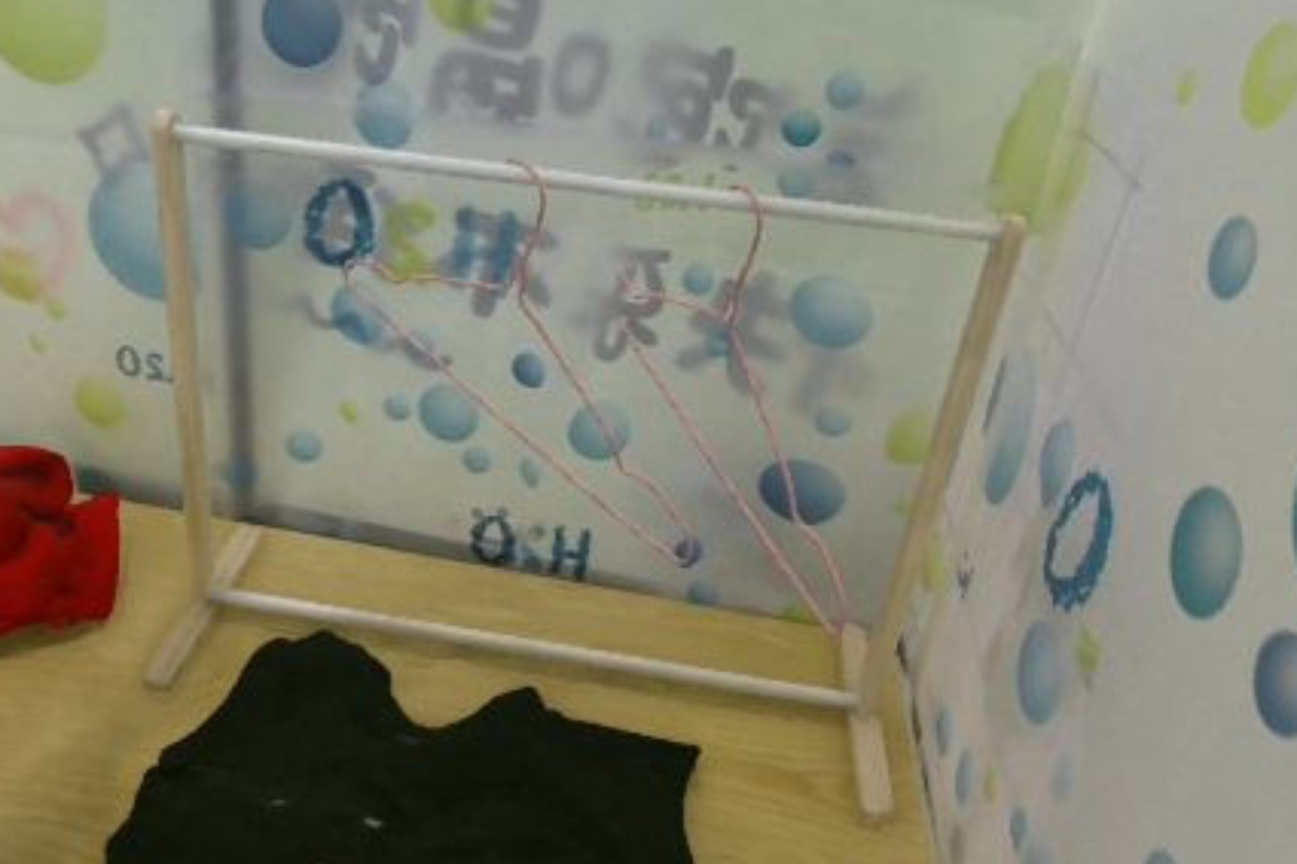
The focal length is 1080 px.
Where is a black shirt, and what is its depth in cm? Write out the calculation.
Position in the image: (236, 831)
Endpoints: (140, 783), (686, 788)
Span in the image = √((686 − 140)² + (788 − 783)²) = 546 px
Actual span ≈ 40.5 cm
Distance from the camera = focal length × actual span / span in the image = 1080 × 40.5 / 546 = 80.1 cm
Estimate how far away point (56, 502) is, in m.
0.998
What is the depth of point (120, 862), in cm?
73.9
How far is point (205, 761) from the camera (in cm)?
79.8
